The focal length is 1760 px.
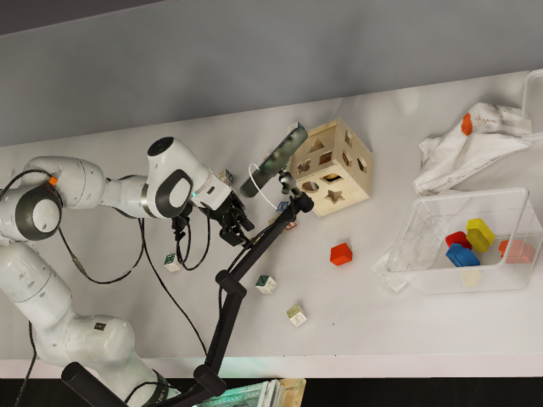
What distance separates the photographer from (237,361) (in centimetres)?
398.0

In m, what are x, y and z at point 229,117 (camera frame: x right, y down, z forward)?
(-0.110, -0.225, 4.599)

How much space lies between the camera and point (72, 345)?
12.308 ft

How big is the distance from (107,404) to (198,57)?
1.30 metres

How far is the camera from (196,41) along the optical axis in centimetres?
438.9

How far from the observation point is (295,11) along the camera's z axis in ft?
13.54

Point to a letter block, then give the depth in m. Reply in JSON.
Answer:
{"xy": [263, 281], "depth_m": 4.025}

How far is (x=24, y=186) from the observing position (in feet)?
12.06

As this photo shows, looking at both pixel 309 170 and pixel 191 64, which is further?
pixel 191 64

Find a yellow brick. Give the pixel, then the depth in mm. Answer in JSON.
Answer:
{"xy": [473, 234], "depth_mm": 3643}

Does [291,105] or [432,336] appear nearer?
[432,336]

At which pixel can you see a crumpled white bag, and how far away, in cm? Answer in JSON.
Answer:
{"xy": [495, 137], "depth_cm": 381.7}

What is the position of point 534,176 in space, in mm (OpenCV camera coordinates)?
(560, -57, 3742)

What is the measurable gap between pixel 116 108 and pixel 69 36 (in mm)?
300

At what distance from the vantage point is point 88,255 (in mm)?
4588

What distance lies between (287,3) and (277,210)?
1.597ft

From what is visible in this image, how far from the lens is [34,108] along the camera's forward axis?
4.98 meters

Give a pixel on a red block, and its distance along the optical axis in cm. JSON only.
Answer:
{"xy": [336, 257], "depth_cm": 391.9}

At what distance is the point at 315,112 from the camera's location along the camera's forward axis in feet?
14.37

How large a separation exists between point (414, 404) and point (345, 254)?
1294 mm

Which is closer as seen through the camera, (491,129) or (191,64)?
(491,129)
